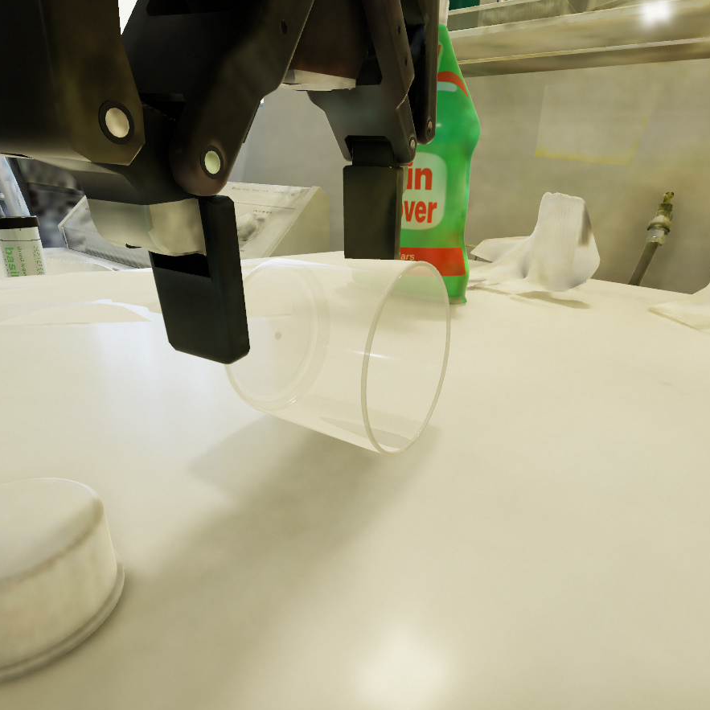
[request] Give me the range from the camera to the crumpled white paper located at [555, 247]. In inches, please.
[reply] approx. 16.8 inches
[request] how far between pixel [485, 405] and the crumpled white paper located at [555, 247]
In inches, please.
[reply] approx. 11.2 inches
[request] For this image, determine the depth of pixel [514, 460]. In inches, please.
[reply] approx. 6.3 inches
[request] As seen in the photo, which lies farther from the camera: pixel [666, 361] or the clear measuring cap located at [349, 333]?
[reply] pixel [666, 361]
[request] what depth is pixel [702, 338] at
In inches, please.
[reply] approx. 12.7 inches
